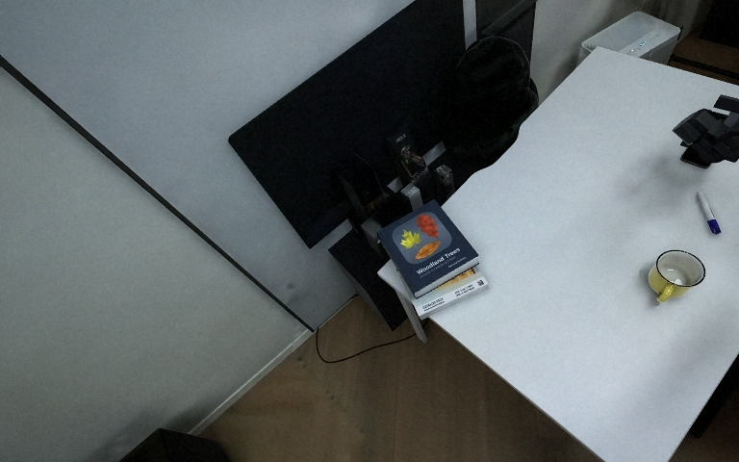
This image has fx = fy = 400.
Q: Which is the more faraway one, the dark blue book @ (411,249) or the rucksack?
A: the rucksack
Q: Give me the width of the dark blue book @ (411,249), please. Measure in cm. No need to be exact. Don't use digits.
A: twenty-one centimetres
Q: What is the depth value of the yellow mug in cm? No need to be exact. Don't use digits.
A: one hundred one centimetres
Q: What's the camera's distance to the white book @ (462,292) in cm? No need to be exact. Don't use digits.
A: one hundred ten centimetres
